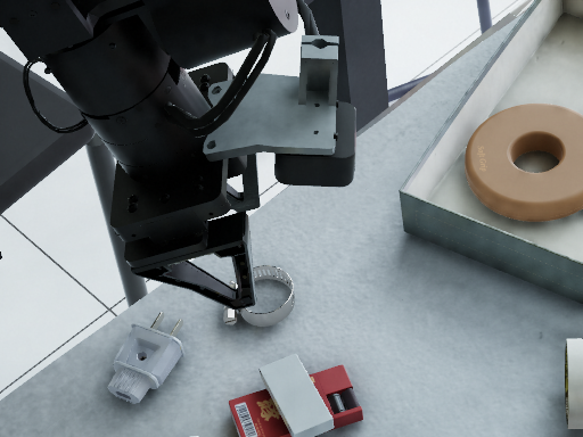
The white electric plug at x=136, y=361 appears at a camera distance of 103.1 cm.
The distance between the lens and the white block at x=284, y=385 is 100.3 cm.
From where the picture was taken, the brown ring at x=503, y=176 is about 108.6 cm away.
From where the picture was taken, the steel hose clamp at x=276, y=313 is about 105.2 cm away.
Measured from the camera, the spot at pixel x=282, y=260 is 109.0 cm away.
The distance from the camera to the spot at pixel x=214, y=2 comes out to 85.7 cm.
